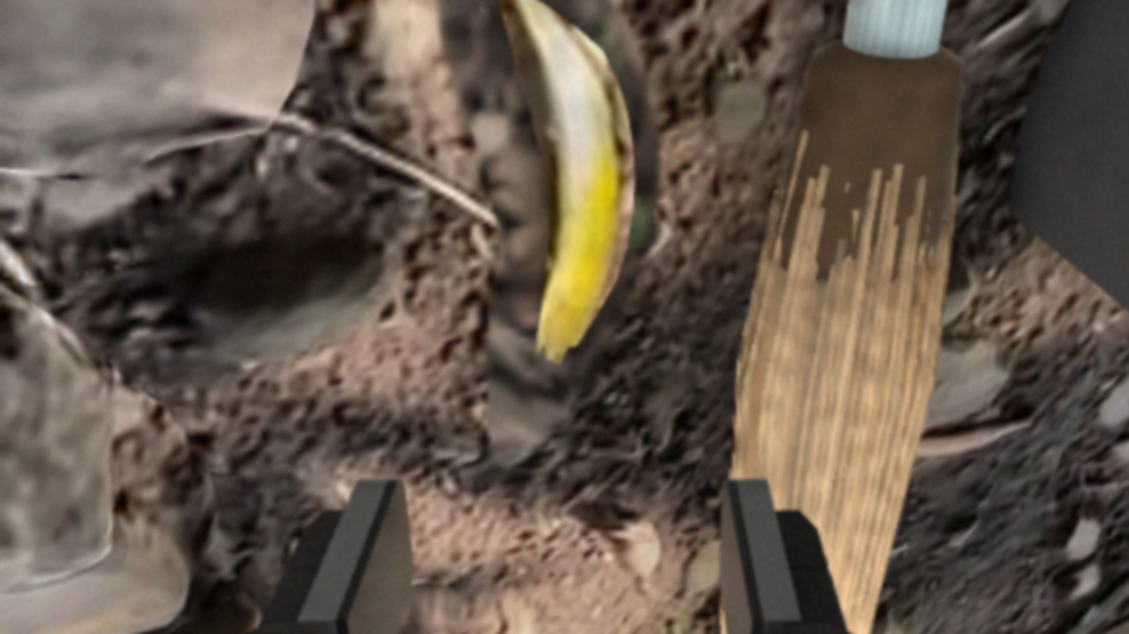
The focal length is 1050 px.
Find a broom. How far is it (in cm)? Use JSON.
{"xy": [797, 430], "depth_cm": 32.0}
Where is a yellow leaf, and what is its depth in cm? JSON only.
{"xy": [593, 117], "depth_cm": 30.6}
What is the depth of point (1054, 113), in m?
0.357
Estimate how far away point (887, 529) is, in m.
0.362
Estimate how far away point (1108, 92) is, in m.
0.330
